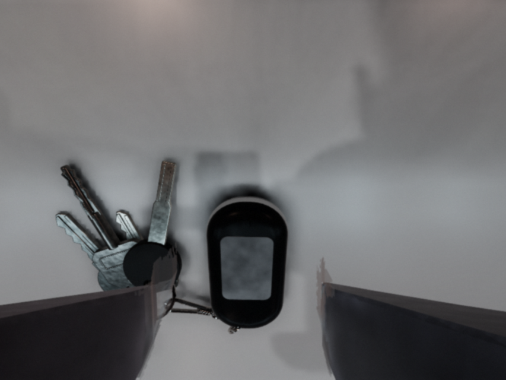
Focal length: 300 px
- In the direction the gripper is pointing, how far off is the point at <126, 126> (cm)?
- Looks like 4 cm.
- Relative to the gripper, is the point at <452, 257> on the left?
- no
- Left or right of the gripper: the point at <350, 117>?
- right
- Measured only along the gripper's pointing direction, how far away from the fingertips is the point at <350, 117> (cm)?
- 4 cm.
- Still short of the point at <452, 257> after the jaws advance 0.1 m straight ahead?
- no
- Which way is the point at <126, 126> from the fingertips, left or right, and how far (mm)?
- 49 mm left, roughly.
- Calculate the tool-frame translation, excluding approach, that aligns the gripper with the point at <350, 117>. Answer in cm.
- Move the gripper 4 cm right and 6 cm up.
